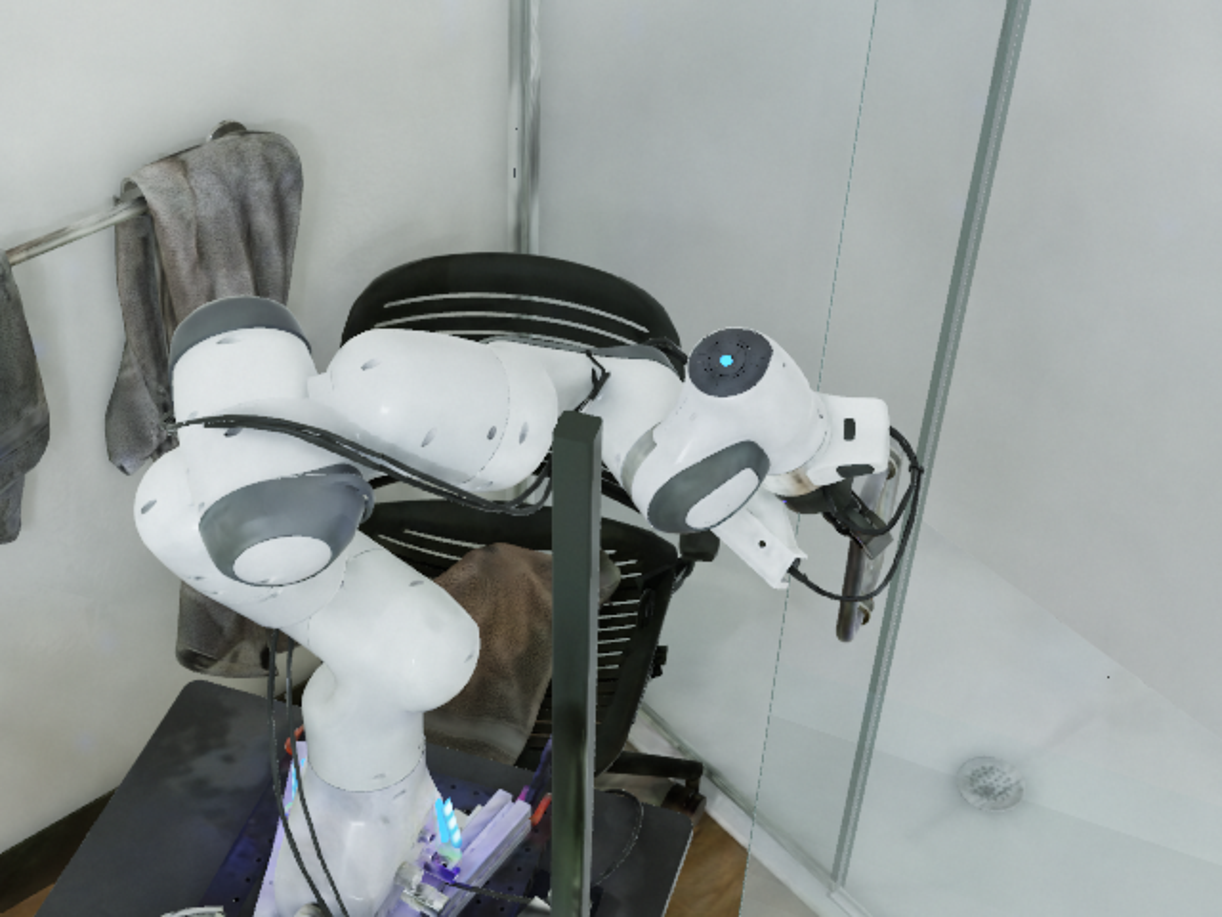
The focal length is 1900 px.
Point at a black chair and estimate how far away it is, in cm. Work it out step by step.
Location: (466, 274)
Edge pixels: (357, 299), (656, 301)
Apparent span = √((656 - 357)² + (301 - 299)²) = 299 px
Actual span ≈ 38.4 cm
Distance from the camera = focal length · actual span / apparent span = 1900 · 38.4 / 299 = 244.0 cm
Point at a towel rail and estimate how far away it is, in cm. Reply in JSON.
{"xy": [31, 251], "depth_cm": 206.9}
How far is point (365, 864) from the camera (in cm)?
176.3
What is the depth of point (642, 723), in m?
3.04
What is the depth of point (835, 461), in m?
1.63
